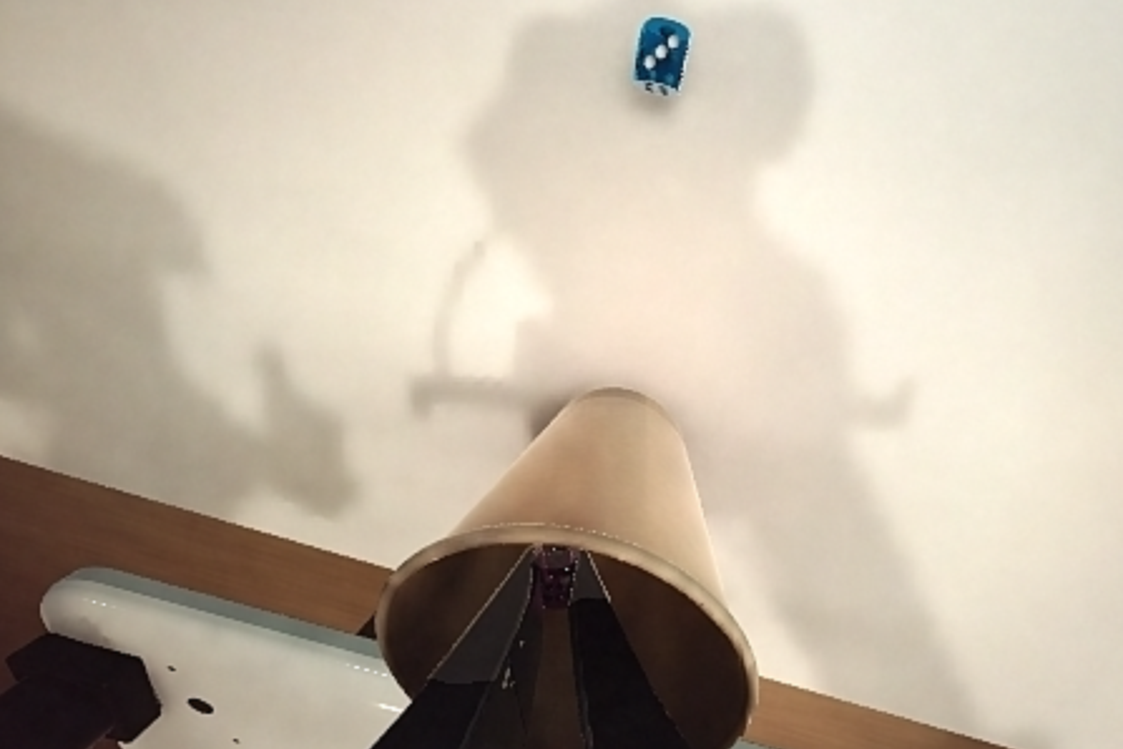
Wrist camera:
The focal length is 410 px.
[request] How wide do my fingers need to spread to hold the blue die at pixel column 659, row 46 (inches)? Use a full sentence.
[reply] The physical width of the blue die at pixel column 659, row 46 comes out to 0.5 inches.
